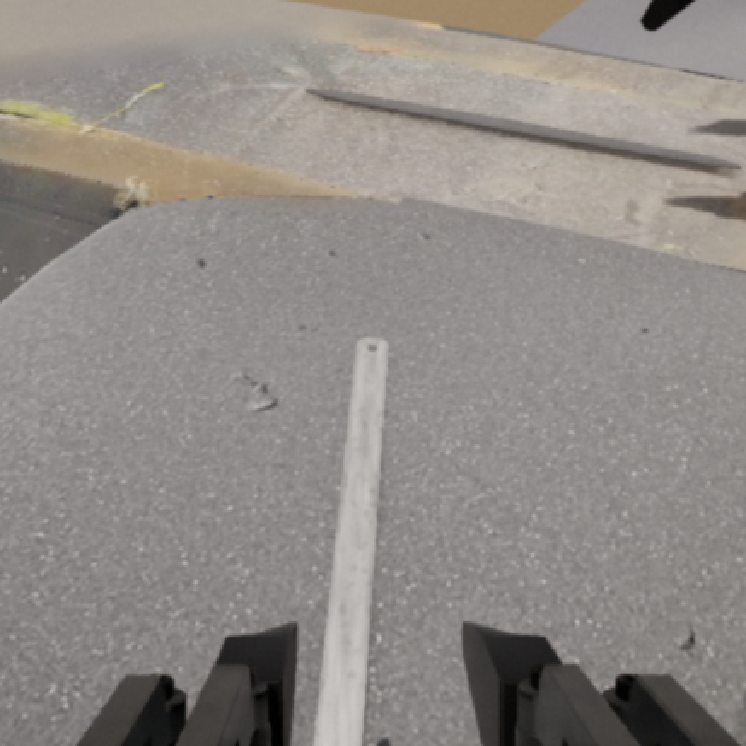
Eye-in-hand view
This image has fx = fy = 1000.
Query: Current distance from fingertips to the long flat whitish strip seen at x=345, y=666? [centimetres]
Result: 7.5cm
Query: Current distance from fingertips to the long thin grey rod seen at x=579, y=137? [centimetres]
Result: 38.3cm
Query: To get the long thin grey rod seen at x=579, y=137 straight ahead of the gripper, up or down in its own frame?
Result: up
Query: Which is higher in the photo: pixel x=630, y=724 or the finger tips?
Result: the finger tips
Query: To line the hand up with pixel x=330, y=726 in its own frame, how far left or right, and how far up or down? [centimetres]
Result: left: 1.2cm, down: 4.4cm
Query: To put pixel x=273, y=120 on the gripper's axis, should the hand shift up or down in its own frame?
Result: up
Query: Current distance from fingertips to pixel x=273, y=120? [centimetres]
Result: 40.5cm
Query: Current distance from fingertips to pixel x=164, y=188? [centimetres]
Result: 34.2cm
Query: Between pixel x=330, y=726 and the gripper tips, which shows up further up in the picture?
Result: the gripper tips
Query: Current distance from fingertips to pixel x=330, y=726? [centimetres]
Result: 6.9cm
